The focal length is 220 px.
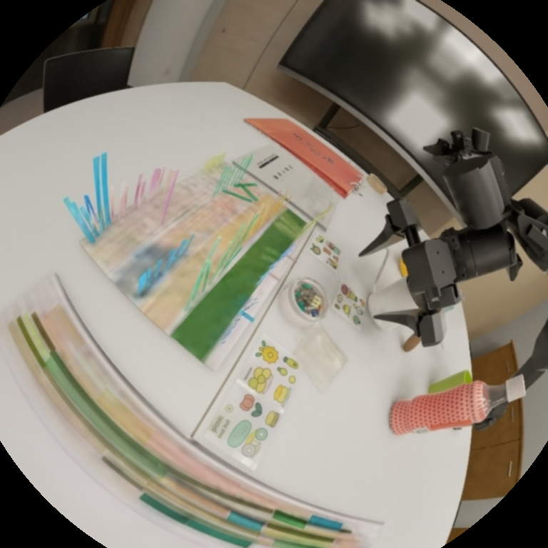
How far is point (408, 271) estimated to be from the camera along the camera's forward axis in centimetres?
19.0

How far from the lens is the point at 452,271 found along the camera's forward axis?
180 mm

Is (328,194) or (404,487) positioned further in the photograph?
(328,194)

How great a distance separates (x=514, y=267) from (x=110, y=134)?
681mm

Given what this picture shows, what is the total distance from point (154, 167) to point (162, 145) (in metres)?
0.080

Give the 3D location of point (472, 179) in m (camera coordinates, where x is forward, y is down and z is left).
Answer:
(0.128, -0.085, -0.179)

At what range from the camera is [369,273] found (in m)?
0.442

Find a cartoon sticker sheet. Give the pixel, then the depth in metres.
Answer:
[349, 303], 0.359 metres

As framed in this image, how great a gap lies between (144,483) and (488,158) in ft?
1.433

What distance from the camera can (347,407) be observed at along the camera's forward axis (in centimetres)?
25.7

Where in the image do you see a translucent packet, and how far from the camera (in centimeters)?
[320,344], 28.2 centimeters

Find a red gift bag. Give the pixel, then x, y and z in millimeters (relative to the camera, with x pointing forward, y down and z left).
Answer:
[298,142], at (622, -424, -79)

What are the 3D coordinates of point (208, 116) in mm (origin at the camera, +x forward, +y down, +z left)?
(491, -440, 183)

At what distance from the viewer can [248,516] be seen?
12.4cm

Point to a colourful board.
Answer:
(229,233)

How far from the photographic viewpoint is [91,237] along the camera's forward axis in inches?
7.45

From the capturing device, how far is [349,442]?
8.98 inches

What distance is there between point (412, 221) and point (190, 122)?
21.01 inches

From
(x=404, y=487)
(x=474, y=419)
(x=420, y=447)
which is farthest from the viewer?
(x=420, y=447)

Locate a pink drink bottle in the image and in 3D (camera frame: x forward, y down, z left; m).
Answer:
[481, 395], at (0.165, 0.159, -0.271)

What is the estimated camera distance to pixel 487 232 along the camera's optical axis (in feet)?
0.508

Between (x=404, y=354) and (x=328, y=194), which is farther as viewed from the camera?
(x=328, y=194)
